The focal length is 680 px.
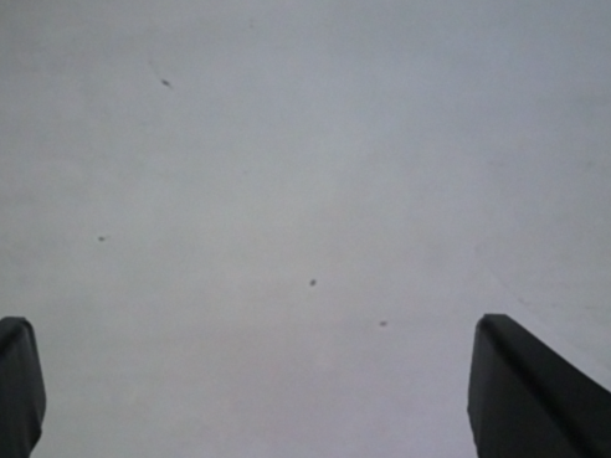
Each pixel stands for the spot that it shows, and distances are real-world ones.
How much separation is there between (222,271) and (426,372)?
98 millimetres

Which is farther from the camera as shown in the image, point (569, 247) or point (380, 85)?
point (380, 85)

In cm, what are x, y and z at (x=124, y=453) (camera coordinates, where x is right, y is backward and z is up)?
(-7.8, -29.2, -9.7)

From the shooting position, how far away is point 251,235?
0.307m

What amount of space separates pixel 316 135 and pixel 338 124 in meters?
0.012

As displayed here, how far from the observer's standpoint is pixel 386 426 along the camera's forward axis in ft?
0.937

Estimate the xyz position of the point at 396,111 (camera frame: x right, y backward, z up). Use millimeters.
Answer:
(42, -313, 54)

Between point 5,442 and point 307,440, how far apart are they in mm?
190

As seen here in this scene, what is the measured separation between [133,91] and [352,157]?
0.112 m

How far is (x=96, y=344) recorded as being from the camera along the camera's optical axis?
11.90 inches

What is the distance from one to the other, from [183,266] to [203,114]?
0.240 feet

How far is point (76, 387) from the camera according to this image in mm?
299

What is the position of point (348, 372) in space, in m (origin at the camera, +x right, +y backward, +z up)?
(0.018, -0.291, -0.061)

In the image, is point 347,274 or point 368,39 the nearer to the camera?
point 347,274

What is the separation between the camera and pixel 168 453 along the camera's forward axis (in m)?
0.290

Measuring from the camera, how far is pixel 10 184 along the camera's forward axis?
0.321 m

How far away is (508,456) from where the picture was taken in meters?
0.109

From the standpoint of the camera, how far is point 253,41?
12.83 inches

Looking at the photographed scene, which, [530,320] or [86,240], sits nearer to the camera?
[530,320]

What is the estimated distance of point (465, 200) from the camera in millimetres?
302

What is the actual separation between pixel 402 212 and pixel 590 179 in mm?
82
